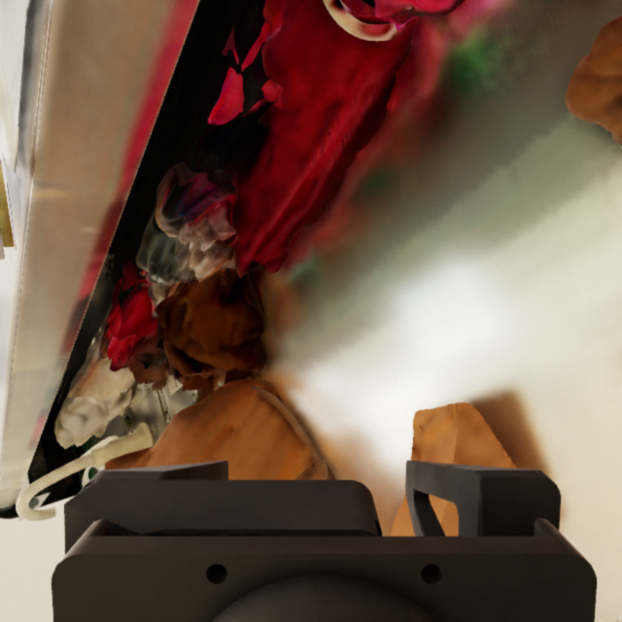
pixel (433,277) depth	31.8 centimeters
the crinkled plastic bag seen at (196,218) depth value	38.8 centimeters
distance camera to the curved cream tube seen at (82,465)	77.1 centimeters
